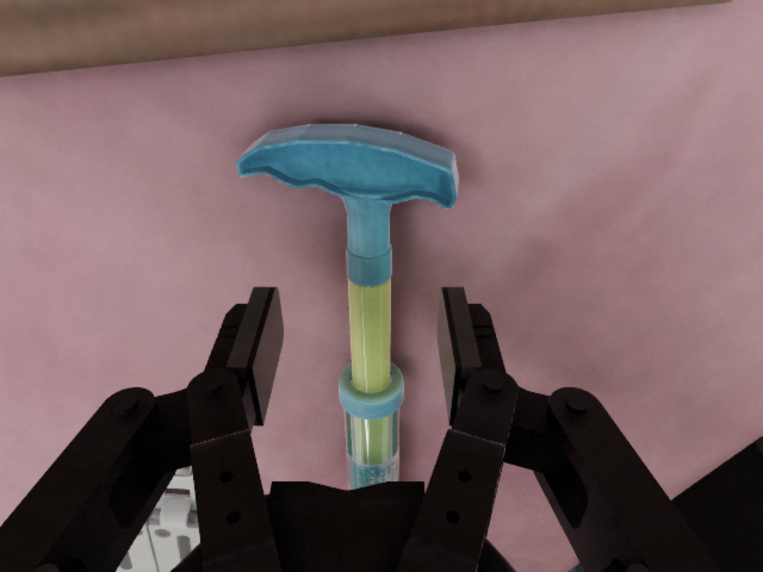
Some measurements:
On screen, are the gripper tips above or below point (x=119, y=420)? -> Above.
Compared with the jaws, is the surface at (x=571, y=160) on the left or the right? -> Right.
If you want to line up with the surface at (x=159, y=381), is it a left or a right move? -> Left.
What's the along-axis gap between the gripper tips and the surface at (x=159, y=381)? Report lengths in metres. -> 0.062 metres.
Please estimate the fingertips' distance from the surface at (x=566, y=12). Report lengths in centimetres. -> 10.7 centimetres.
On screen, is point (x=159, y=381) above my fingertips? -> No.
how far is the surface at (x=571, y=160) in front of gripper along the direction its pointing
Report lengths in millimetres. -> 62 millimetres.
